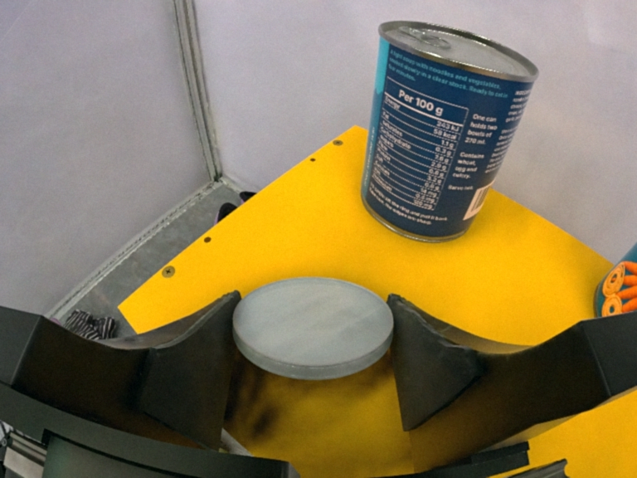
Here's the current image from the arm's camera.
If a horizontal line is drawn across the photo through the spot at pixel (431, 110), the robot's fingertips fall below it.
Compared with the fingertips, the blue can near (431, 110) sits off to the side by 52 mm to the right.
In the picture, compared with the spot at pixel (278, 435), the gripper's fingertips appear higher.
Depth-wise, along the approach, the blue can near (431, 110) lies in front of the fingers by 49 mm.
